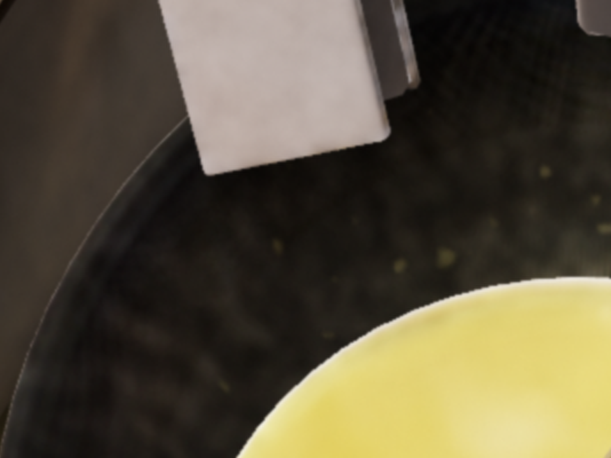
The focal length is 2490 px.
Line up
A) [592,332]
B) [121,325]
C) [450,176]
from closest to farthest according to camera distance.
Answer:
[592,332], [121,325], [450,176]

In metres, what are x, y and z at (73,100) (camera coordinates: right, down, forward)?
(-0.055, -0.030, 0.589)

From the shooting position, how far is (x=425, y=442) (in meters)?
0.42

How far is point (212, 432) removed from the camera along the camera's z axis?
0.48 m

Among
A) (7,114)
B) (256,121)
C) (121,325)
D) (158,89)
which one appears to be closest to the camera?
(256,121)

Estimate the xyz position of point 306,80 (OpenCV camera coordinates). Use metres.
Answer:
(0.000, -0.023, 0.385)

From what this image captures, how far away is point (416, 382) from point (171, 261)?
7.1 centimetres

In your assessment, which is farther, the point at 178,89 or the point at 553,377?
the point at 178,89

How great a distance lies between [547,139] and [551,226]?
0.69 inches

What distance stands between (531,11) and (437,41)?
19 millimetres

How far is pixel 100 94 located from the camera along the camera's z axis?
0.60 metres

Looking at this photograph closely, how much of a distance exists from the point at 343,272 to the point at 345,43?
0.12 metres

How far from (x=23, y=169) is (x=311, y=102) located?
20.7cm

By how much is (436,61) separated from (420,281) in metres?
0.05

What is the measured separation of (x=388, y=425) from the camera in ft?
1.37

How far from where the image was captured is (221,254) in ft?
1.57

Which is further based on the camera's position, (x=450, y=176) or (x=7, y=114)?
(x=7, y=114)

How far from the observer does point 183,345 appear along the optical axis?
1.568 feet

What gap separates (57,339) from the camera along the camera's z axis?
17.83 inches

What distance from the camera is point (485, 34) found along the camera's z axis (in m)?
0.48

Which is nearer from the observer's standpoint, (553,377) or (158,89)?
(553,377)

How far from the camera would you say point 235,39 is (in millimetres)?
385

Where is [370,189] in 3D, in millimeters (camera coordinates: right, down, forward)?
(13, -8, 493)
